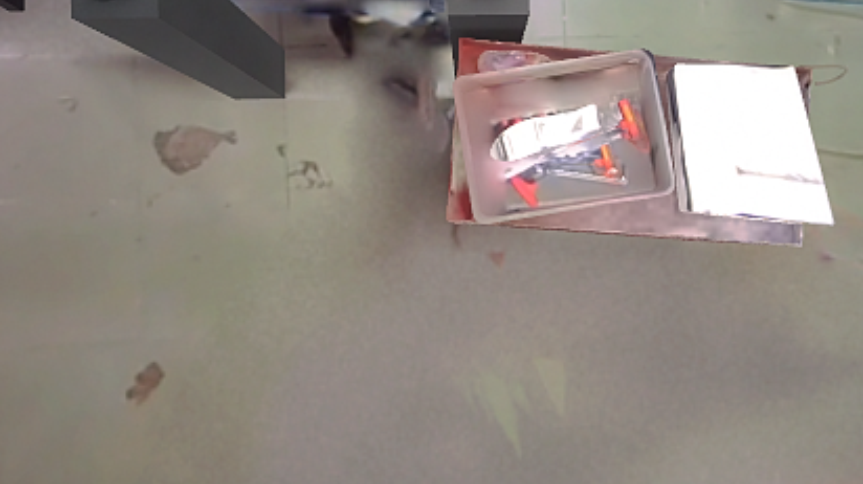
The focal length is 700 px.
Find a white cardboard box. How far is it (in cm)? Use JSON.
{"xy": [736, 158], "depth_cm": 128.4}
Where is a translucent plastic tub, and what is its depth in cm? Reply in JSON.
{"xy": [644, 170], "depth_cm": 134.2}
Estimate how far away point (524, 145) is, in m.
1.315
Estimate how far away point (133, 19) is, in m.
1.172
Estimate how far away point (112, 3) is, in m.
1.159
